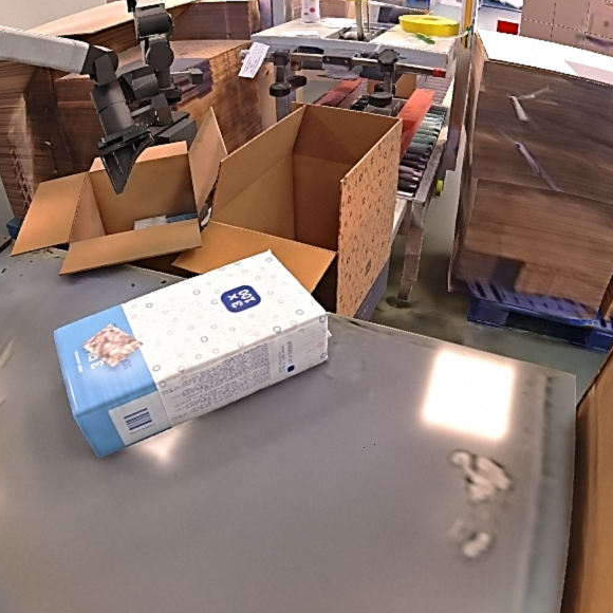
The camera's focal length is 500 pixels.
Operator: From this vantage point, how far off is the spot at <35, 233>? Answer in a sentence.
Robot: That's 0.89 meters.
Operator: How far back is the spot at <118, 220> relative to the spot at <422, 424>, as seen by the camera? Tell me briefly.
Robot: 0.65 meters behind.
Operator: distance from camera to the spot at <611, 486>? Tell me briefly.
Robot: Estimated at 0.44 meters.
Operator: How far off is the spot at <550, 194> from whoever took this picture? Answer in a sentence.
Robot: The camera is 1.44 meters from the spot at <550, 194>.
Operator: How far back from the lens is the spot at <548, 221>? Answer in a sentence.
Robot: It's about 1.49 meters away.
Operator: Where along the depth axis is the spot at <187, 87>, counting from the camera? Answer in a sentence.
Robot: The camera is 1.56 meters from the spot at <187, 87>.
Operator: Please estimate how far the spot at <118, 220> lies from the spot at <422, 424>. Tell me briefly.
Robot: Somewhere around 0.97 meters.
